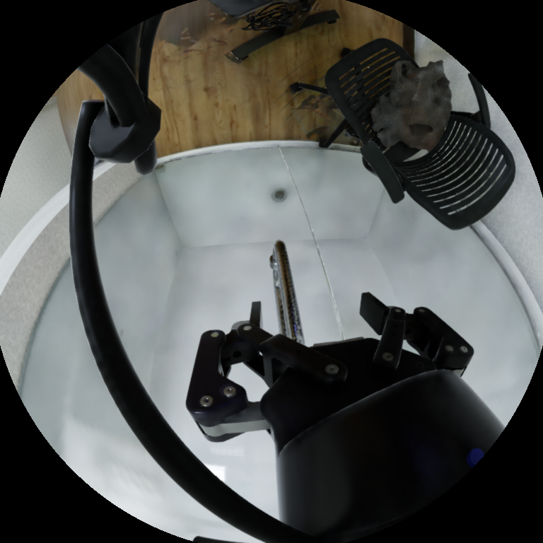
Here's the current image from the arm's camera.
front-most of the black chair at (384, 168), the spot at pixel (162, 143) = black chair at (384, 168)
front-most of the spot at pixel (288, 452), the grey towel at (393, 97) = spot at pixel (288, 452)
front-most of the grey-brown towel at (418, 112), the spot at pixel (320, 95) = grey-brown towel at (418, 112)
